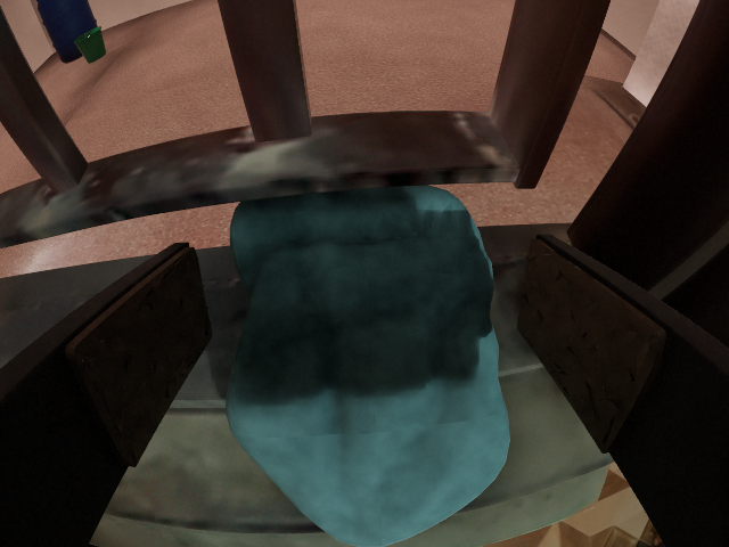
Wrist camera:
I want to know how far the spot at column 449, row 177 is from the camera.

about 7.4 centimetres

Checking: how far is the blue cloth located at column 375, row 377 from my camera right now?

about 8.1 centimetres

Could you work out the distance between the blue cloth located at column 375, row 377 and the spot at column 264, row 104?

about 6.6 centimetres

